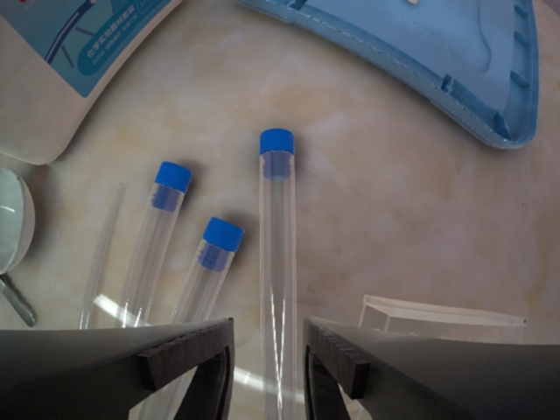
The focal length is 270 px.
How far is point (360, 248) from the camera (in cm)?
12.1
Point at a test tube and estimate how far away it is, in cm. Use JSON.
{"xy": [273, 254], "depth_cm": 10.5}
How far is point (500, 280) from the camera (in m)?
0.116
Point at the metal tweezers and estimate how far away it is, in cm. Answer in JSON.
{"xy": [25, 311], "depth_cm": 10.8}
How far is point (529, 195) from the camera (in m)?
0.126
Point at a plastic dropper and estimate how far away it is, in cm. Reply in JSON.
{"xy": [88, 290], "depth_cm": 10.9}
